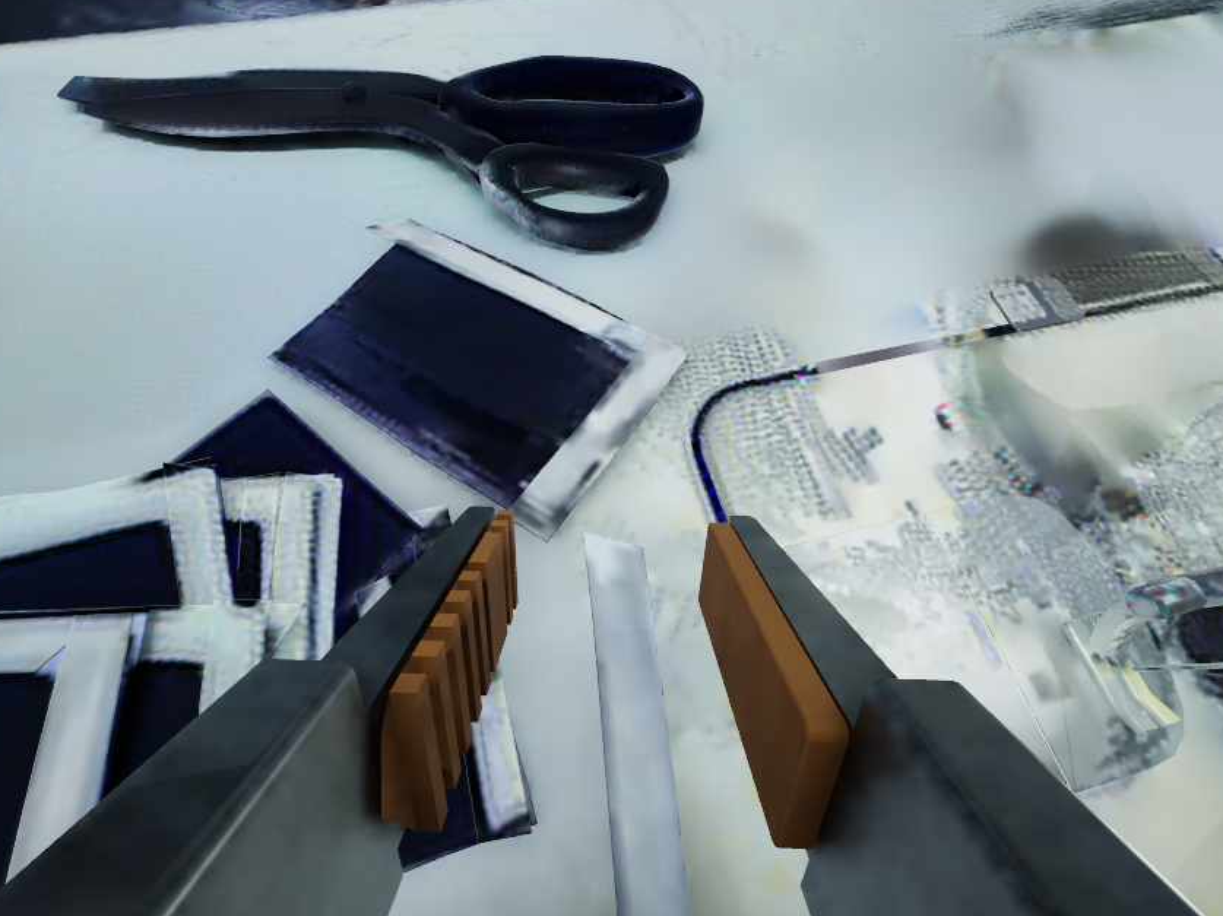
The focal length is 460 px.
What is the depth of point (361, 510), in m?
0.118
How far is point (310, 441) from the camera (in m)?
0.123
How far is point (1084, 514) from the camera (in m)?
0.129
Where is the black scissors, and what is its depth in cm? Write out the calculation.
Position in the image: (598, 139)
Edges: (71, 101), (651, 159)
Apparent size = sqrt((651 - 71)^2 + (159 - 101)^2) = 583 px
True size ≈ 22.4 cm
Distance = focal length * true size / apparent size = 460 * 22.4 / 583 = 17.7 cm
